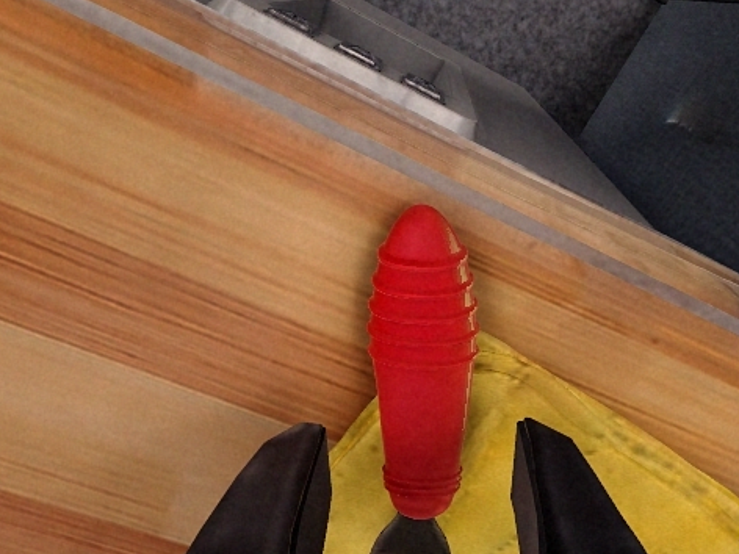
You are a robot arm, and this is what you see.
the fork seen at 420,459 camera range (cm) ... 13
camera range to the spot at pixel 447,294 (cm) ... 11
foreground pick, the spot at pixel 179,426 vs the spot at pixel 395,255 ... spot at pixel 395,255
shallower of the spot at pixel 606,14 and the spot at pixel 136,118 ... spot at pixel 136,118
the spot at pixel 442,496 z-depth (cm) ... 14
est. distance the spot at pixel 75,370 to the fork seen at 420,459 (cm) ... 9
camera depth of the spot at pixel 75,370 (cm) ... 14
